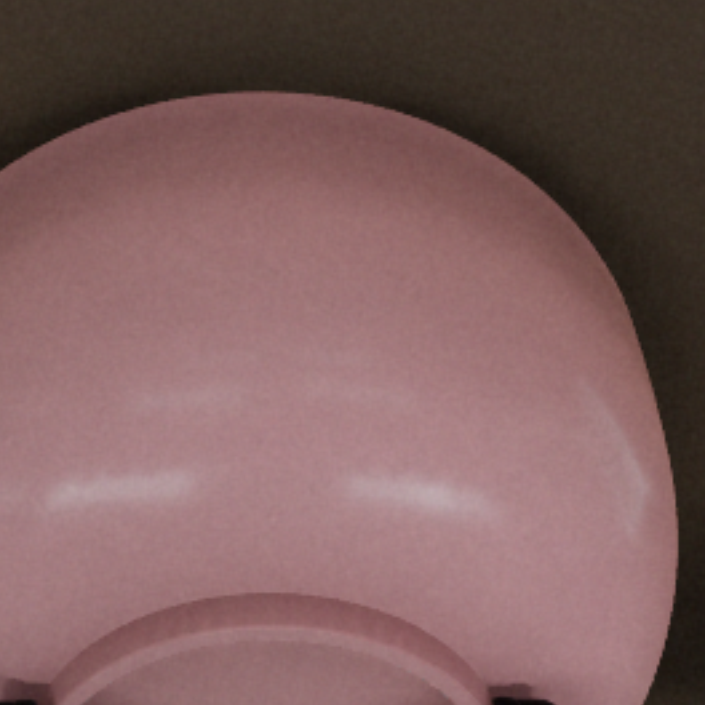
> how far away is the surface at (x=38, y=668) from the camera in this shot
Looks like 9.1 centimeters.
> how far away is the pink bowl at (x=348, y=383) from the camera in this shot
Looks like 8.9 centimeters.
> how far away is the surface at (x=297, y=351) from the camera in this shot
Looks like 8.9 centimeters.
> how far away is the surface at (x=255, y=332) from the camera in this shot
Looks like 8.9 centimeters.
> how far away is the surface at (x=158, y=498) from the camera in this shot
Looks like 8.6 centimeters.
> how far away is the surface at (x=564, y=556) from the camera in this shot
Looks like 9.8 centimeters.
